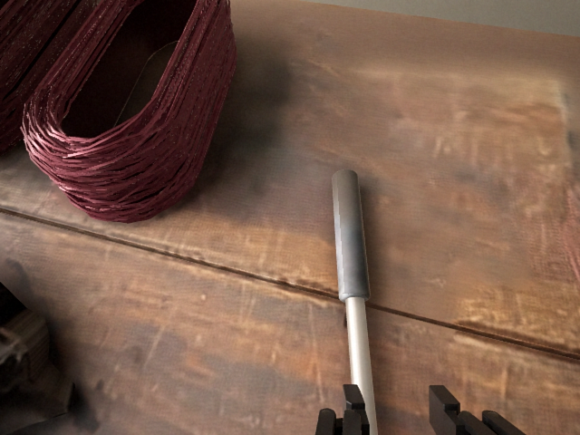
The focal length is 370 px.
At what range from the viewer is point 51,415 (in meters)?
0.234

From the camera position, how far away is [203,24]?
33.5cm

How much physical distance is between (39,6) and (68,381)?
0.361 meters

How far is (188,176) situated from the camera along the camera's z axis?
12.97 inches

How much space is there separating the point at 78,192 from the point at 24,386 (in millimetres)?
139

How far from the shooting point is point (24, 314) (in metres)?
0.263

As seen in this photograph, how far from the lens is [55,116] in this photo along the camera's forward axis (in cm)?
28.6

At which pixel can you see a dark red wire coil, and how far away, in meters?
(130, 173), 0.278 meters

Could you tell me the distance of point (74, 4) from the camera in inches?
16.98

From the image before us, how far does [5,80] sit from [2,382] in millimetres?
266

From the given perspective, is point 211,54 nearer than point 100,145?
No

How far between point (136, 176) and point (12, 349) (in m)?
0.138

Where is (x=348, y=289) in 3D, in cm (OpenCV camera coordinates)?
(4.2, 5.1, 26.6)

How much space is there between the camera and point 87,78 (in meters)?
0.326

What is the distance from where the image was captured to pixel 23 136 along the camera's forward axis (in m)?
0.371

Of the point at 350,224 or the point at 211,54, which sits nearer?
the point at 350,224

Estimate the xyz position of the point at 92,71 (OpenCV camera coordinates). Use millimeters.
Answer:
(-177, -132, 336)

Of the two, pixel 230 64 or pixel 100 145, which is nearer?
pixel 100 145
